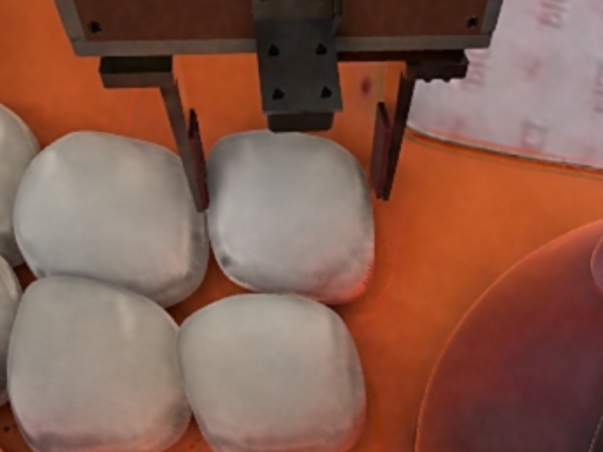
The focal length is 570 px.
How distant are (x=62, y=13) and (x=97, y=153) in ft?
0.300

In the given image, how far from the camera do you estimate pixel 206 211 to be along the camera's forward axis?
0.311m

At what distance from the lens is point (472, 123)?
0.345 metres

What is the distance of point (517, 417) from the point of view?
0.179 meters

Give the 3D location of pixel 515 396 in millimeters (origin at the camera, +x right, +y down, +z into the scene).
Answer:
(76, 60, 187)

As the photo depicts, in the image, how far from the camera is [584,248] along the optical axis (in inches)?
8.72

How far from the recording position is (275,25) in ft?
0.696

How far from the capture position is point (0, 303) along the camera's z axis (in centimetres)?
27.8

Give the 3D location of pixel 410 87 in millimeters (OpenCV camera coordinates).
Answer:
(47, -56, 251)

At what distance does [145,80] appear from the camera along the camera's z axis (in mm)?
231

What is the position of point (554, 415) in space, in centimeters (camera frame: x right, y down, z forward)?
(7.7, 5.8, 16.0)

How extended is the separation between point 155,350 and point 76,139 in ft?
0.350

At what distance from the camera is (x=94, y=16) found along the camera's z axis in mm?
211

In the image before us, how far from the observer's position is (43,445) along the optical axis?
0.267m
